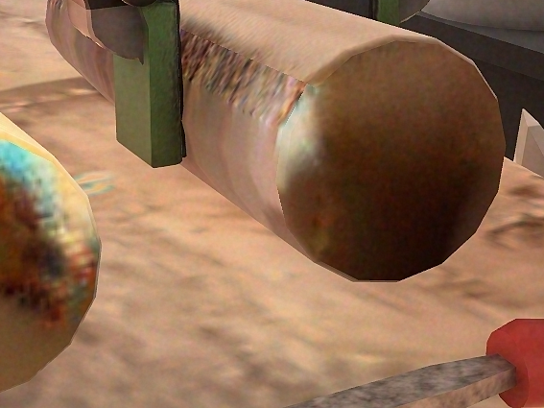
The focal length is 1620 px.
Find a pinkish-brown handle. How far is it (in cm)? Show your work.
Location: (364, 192)
Edge pixels: (289, 244), (356, 15)
Span in the image = √((356 − 289)² + (244 − 15)²) = 239 px
Actual span ≈ 5.0 cm
Distance from the camera = focal length × actual span / span in the image = 1620 × 5.0 / 239 = 33.9 cm
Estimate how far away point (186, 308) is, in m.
0.33
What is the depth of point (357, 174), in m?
0.32
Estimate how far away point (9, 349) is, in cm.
28.7
